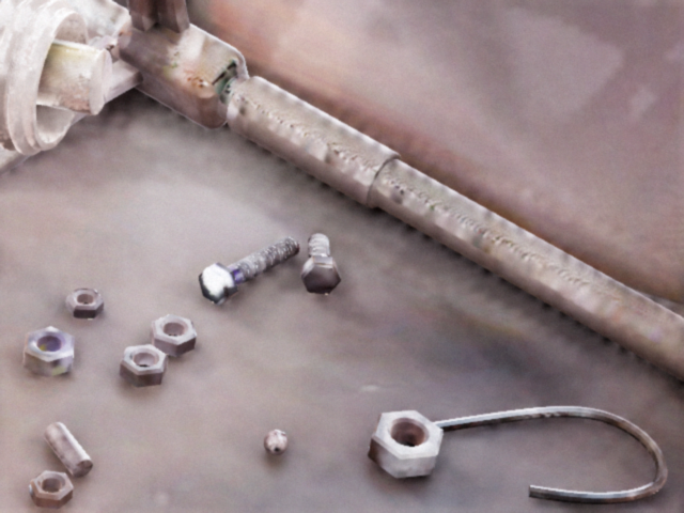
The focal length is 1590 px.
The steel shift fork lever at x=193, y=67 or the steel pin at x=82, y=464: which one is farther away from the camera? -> steel shift fork lever
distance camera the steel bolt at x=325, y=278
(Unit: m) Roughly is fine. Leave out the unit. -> 0.40
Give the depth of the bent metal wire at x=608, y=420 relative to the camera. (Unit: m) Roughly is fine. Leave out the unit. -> 0.37
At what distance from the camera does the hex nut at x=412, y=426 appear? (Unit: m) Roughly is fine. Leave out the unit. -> 0.36
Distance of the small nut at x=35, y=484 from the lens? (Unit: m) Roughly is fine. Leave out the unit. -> 0.33
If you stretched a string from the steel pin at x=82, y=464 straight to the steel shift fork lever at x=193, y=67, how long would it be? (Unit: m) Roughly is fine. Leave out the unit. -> 0.14
